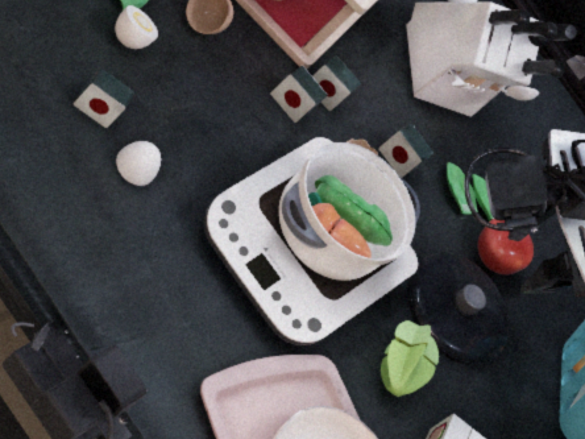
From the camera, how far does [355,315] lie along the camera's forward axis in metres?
1.736

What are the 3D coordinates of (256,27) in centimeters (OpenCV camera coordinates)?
(-3.5, -18.4, 184.0)

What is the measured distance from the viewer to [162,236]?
5.432 feet

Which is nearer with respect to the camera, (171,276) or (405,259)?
(171,276)

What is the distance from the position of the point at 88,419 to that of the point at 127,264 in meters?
0.162

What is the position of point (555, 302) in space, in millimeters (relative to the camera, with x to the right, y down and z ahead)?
(258, 82, 1890)

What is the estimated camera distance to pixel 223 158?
1.737 metres

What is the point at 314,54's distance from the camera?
185.2 cm

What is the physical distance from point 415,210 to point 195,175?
0.198 m

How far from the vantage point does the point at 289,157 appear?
5.692 feet

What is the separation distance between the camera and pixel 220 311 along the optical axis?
1652mm

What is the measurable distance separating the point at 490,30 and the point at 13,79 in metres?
0.474

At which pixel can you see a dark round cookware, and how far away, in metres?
[457,324], 1.781 metres

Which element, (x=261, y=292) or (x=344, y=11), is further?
(x=344, y=11)

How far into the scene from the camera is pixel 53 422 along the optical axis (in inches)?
59.54

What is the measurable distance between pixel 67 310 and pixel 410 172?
432 mm

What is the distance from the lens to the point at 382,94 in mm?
1894

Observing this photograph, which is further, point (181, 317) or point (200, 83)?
point (200, 83)
